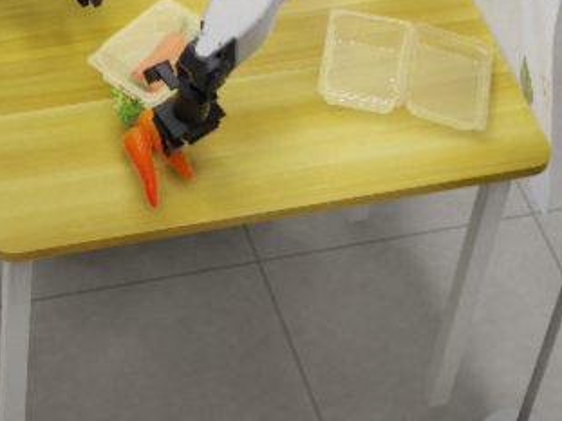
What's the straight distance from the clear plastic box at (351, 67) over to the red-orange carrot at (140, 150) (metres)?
0.44m
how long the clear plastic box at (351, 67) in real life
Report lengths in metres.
0.29m
